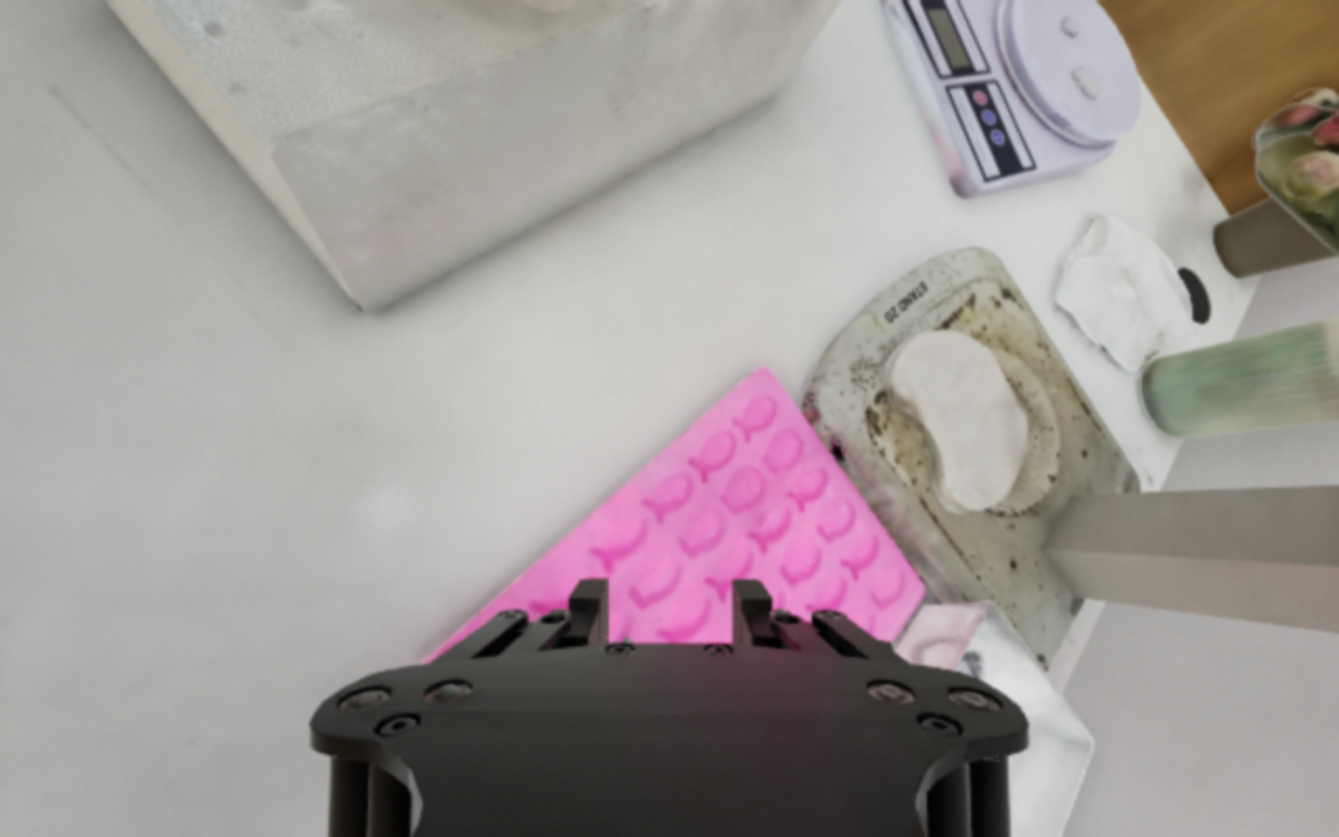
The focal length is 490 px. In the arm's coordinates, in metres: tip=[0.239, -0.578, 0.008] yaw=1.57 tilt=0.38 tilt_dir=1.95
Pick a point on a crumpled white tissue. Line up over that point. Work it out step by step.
Crumpled white tissue: pixel (1114, 302)
Spot straight below the gripper: (604, 580)
Error right in the picture ≈ 0.382 m
Error up in the picture ≈ 0.181 m
Picture right, in the arm's axes = (cos(yaw), sin(yaw)) = (cos(1.57), sin(1.57)) = (0.001, 1.000)
Picture up, in the arm's axes = (-sin(yaw), cos(yaw)) = (-1.000, 0.001)
Move = error right × picture right + error up × picture up = 0.382 × (0.001, 1.000) + 0.181 × (-1.000, 0.001) = (-0.181, 0.382) m
Goal = tip + move = (0.239, -0.578) + (-0.181, 0.382) = (0.058, -0.196) m
Length of the move = √((-0.181)² + 0.382²) = 0.423 m
Lined up before the move (within 0.02 m)? 0.423 ≥ 0.02, so no
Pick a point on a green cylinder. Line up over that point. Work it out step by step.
Green cylinder: pixel (1208, 383)
Spot straight below the gripper: (604, 580)
Error right in the picture ≈ 0.420 m
Error up in the picture ≈ 0.115 m
Picture right, in the arm's axes = (cos(yaw), sin(yaw)) = (cos(1.57), sin(1.57)) = (0.001, 1.000)
Picture up, in the arm's axes = (-sin(yaw), cos(yaw)) = (-1.000, 0.001)
Move = error right × picture right + error up × picture up = 0.420 × (0.001, 1.000) + 0.115 × (-1.000, 0.001) = (-0.115, 0.420) m
Goal = tip + move = (0.239, -0.578) + (-0.115, 0.420) = (0.124, -0.158) m
Length of the move = √((-0.115)² + 0.420²) = 0.435 m
Lined up before the move (within 0.02 m)? 0.435 ≥ 0.02, so no
